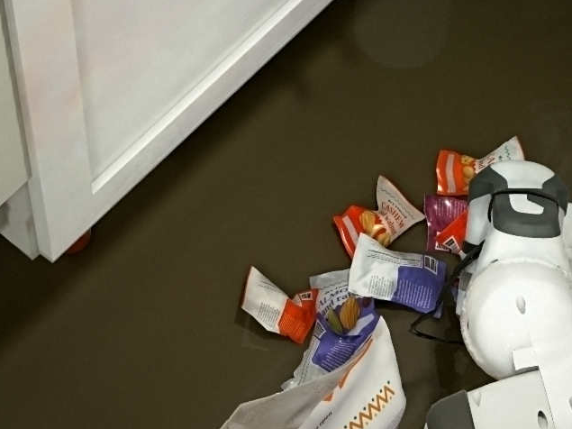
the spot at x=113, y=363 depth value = 2.50 meters
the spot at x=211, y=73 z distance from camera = 2.10 meters
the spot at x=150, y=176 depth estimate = 2.61 meters
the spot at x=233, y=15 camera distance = 2.05 meters
